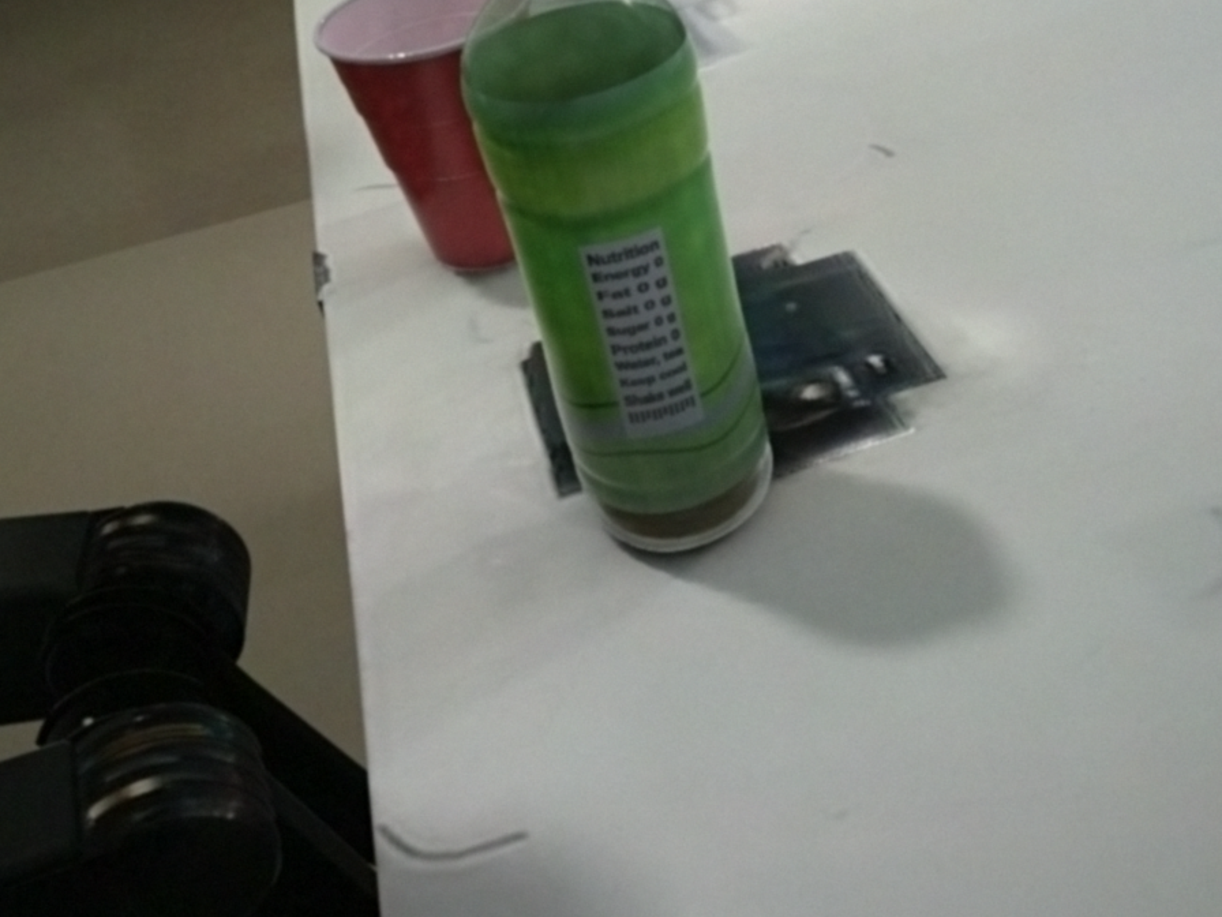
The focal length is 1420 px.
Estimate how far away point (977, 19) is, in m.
0.777
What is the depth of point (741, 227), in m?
0.638
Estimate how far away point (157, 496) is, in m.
1.779
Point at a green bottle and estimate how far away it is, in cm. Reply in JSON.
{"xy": [606, 63], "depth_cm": 37.2}
